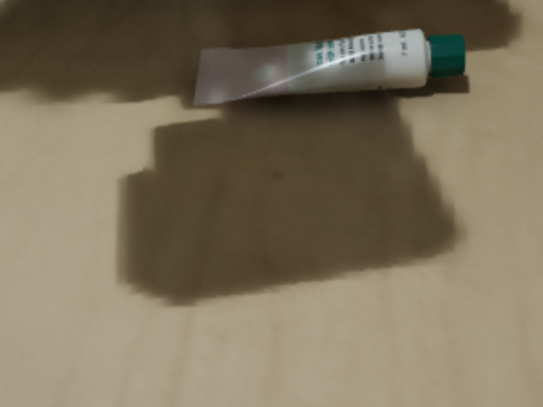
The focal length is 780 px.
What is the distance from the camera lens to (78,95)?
210 millimetres

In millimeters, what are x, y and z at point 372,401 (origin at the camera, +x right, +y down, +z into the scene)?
(16, 32, 130)

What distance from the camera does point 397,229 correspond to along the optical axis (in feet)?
0.54

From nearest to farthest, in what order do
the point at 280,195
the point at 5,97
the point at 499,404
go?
the point at 499,404 → the point at 280,195 → the point at 5,97

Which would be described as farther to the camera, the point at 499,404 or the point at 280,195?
the point at 280,195

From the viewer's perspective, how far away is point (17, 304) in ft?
0.49

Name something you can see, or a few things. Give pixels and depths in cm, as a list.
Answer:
- small white tube (343, 61): 19.8 cm

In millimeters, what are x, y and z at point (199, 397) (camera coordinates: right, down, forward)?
(-12, 32, 131)

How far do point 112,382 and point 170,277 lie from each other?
1.04 inches

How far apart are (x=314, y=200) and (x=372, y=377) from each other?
1.90 inches

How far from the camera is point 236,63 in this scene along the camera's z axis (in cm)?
20.9

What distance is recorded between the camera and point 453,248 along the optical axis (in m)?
0.16

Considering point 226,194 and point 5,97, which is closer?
point 226,194

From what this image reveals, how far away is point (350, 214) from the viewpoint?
168mm

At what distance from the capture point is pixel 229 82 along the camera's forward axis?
20.5 cm

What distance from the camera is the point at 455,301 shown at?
14.7cm

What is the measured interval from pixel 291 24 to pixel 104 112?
0.07m

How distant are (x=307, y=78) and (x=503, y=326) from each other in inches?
3.31
